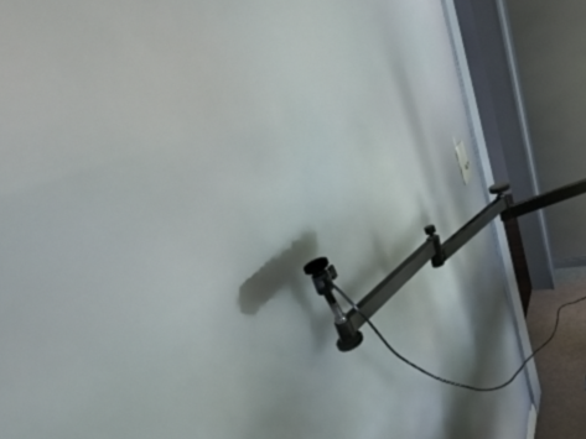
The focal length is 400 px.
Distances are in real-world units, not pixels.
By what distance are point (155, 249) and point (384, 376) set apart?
44.1 cm

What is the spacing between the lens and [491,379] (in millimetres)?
1049

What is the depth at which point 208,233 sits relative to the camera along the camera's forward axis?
1.496 ft

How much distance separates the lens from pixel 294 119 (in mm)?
598

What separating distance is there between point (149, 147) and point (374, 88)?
50.4cm

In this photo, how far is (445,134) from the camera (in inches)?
41.59

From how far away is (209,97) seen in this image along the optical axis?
1.633 feet

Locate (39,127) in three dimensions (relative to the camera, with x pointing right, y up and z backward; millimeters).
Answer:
(-182, 62, -370)

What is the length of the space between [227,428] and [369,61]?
681 millimetres

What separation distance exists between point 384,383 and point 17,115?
577 millimetres

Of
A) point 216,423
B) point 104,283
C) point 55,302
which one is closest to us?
point 55,302

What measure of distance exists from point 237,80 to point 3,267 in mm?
317

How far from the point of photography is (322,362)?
539 mm

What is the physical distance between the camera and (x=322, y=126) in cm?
64.5

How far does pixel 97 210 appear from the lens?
15.10 inches

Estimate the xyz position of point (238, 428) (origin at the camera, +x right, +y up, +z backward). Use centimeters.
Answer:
(-5.2, -23.1, -42.5)

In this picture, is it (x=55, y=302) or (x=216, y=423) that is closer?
(x=55, y=302)

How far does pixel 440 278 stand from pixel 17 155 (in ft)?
2.582

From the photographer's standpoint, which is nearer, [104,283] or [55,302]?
[55,302]

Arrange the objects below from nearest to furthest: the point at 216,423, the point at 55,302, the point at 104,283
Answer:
1. the point at 55,302
2. the point at 104,283
3. the point at 216,423

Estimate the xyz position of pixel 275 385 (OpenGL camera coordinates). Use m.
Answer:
(-0.013, -0.206, -0.473)

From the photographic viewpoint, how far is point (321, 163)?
2.049 feet
